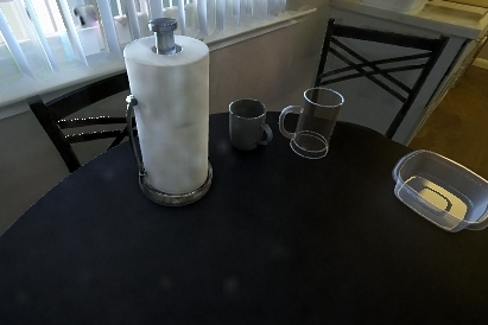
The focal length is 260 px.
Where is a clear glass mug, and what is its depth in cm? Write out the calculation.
Location: (314, 139)
Edge pixels: (297, 154), (318, 87)
Size in pixels = sqrt((318 - 297)^2 + (154 - 87)^2) = 70 px
Real size: about 17.0 cm
Distance = focal length * real size / size in pixels = 260 * 17.0 / 70 = 63.1 cm
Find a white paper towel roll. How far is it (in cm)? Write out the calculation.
Location: (169, 126)
Edge pixels: (135, 115), (208, 115)
Size in pixels = 208 - 135 = 73 px
Real size: about 12.4 cm
Distance = focal length * real size / size in pixels = 260 * 12.4 / 73 = 44.2 cm
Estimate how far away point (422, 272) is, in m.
0.453
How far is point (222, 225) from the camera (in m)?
0.505
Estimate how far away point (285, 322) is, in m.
0.388
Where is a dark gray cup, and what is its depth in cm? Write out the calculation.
Location: (240, 120)
Edge pixels: (242, 98), (254, 148)
Size in pixels = sqrt((254 - 242)^2 + (148 - 98)^2) = 51 px
Real size: about 12.7 cm
Distance = focal length * real size / size in pixels = 260 * 12.7 / 51 = 64.7 cm
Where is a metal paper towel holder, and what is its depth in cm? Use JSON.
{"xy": [183, 197], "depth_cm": 53.0}
